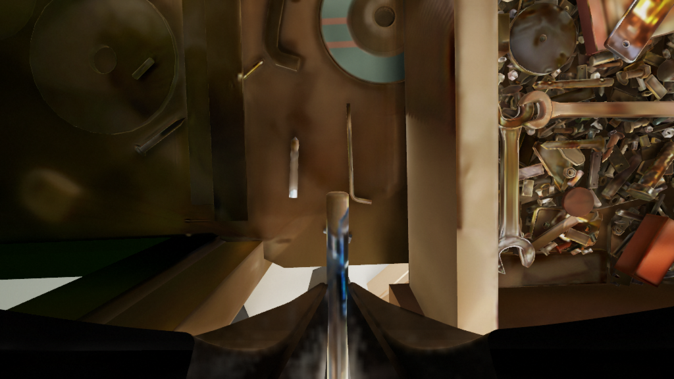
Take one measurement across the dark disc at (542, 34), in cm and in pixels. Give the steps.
Actual size ≈ 4.6 cm
Opposite edges: (540, 75), (545, 2)
Apparent size = √((545 - 540)² + (75 - 2)²) = 73 px
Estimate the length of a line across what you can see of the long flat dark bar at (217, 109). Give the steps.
Actual size ≈ 4.8 cm
Opposite edges: (187, 111), (244, 109)
Apparent size = √((244 - 187)² + (111 - 109)²) = 57 px
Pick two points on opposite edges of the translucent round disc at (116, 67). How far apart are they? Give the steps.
Actual size ≈ 11.9 cm
Opposite edges: (31, 67), (178, 67)
Apparent size = 178 - 31 = 147 px
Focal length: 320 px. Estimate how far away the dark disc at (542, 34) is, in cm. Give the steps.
Distance = focal length × actual size / apparent size = 320 × 4.6 / 73 = 20.2 cm
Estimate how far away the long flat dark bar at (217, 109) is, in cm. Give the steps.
Distance = focal length × actual size / apparent size = 320 × 4.8 / 57 = 26.9 cm
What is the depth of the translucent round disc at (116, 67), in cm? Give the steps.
Distance = focal length × actual size / apparent size = 320 × 11.9 / 147 = 25.9 cm
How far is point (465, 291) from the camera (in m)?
0.142
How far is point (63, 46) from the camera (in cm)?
25.2
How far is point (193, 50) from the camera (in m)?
0.254
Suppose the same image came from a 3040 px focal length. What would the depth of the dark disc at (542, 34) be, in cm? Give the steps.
Distance = focal length × actual size / apparent size = 3040 × 4.6 / 73 = 191.6 cm
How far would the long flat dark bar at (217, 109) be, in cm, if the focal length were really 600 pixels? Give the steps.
Distance = focal length × actual size / apparent size = 600 × 4.8 / 57 = 50.5 cm
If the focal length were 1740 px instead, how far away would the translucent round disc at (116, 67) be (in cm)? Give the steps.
Distance = focal length × actual size / apparent size = 1740 × 11.9 / 147 = 140.9 cm
